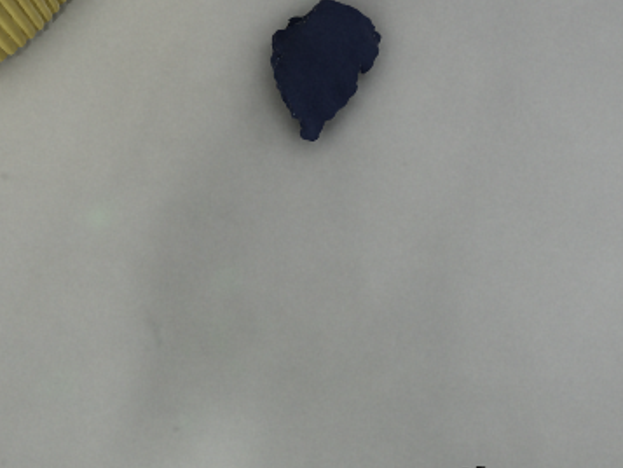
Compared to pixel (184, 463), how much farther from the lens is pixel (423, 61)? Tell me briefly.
The depth gap between pixel (184, 463) and the farther pixel (423, 61) is 1.3 in.
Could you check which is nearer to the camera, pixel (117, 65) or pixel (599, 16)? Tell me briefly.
Looking at pixel (117, 65) and pixel (599, 16), the camera sits closer to pixel (117, 65).
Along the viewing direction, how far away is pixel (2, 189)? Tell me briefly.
Along the camera's viewing axis, pixel (2, 189) is 6.5 in out.
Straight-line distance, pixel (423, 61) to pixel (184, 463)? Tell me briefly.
The actual distance between pixel (423, 61) and pixel (184, 463) is close to 7.1 in.
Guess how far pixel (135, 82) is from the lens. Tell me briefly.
The estimated depth of pixel (135, 82) from the camera is 7.0 in.
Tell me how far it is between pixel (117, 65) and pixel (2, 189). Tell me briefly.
Going straight from pixel (117, 65) to pixel (2, 189) covers 2.5 in.
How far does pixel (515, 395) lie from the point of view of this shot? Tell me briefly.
The camera sees pixel (515, 395) at a depth of 7.1 in.
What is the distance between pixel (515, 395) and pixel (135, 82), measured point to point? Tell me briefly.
The straight-line distance between pixel (515, 395) and pixel (135, 82) is 7.4 in.
